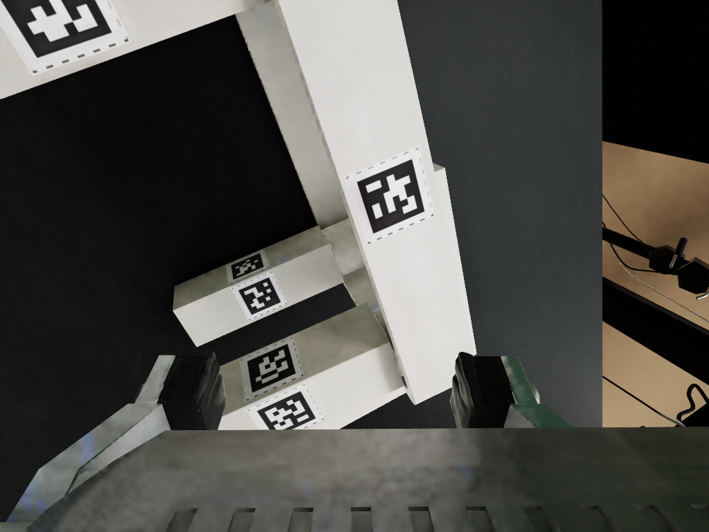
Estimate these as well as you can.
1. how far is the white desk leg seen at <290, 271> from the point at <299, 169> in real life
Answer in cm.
about 6.4 cm
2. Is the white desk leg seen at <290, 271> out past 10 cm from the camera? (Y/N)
Y
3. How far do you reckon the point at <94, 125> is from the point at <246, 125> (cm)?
about 7.9 cm
